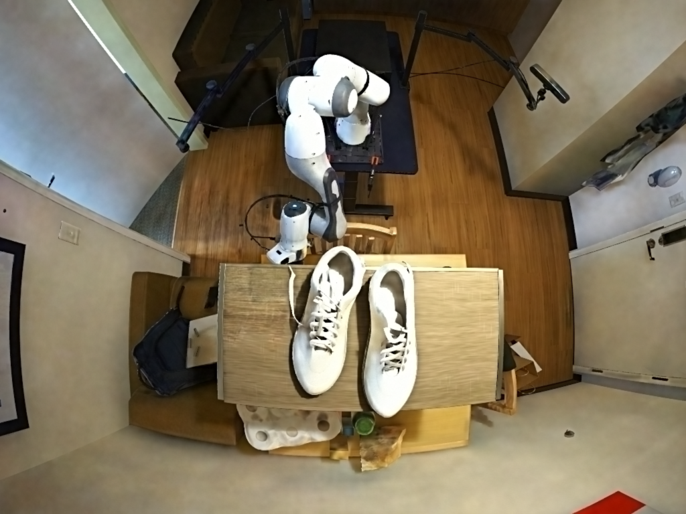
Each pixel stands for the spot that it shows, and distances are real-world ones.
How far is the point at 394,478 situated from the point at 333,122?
4.973ft

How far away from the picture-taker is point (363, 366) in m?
0.582

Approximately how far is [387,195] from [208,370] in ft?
5.247

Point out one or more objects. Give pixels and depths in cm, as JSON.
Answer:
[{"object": "dark backpack", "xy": [157, 364], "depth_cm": 112.6}, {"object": "white sneaker", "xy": [316, 349], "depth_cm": 54.8}, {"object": "chair", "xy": [367, 229], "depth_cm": 119.6}, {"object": "carrier bag", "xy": [522, 373], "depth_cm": 162.1}]

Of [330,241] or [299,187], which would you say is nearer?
[330,241]

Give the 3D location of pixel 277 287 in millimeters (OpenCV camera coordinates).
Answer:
(-136, 63, 622)

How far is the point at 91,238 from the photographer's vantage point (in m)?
1.021

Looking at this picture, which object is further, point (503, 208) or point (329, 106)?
point (503, 208)

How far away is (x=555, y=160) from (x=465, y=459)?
1.740 metres

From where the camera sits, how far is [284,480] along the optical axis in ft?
2.983

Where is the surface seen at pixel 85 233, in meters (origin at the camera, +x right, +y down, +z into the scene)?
(-1.093, -0.098, 0.980)

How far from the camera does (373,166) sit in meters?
1.263

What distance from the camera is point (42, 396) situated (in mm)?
647

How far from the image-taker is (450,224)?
82.38 inches

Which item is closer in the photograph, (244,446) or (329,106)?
(329,106)

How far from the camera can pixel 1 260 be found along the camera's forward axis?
531 mm

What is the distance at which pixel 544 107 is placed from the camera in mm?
1507

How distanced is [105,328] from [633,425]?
254.1 centimetres
